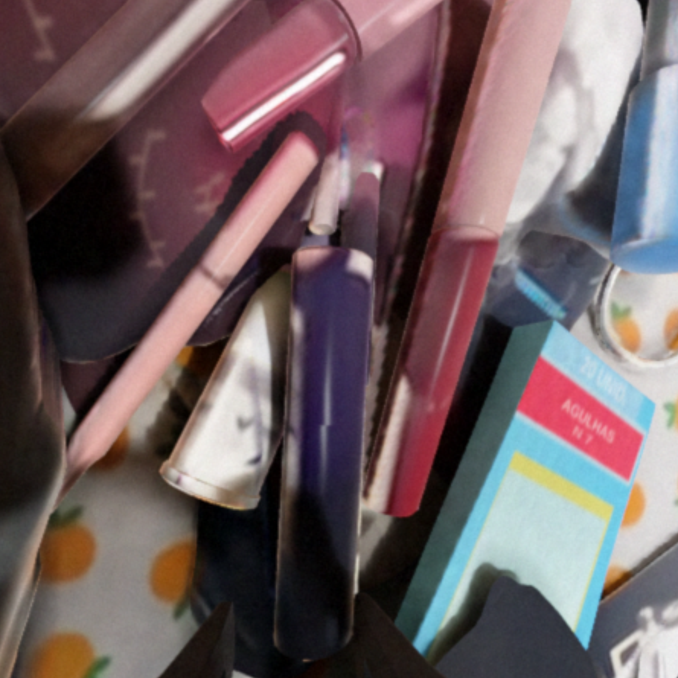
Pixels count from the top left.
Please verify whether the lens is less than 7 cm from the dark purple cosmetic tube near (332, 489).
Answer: no
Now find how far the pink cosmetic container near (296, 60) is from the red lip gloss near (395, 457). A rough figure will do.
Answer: 9 cm
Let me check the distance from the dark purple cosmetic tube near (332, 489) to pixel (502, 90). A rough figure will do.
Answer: 9 cm
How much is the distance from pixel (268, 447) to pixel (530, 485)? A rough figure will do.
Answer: 7 cm
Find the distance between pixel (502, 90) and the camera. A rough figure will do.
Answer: 10 cm
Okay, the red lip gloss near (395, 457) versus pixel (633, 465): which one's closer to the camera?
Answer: the red lip gloss near (395, 457)
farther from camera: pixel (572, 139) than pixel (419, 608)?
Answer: yes
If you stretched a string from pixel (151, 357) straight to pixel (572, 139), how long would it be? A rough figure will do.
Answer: 12 cm
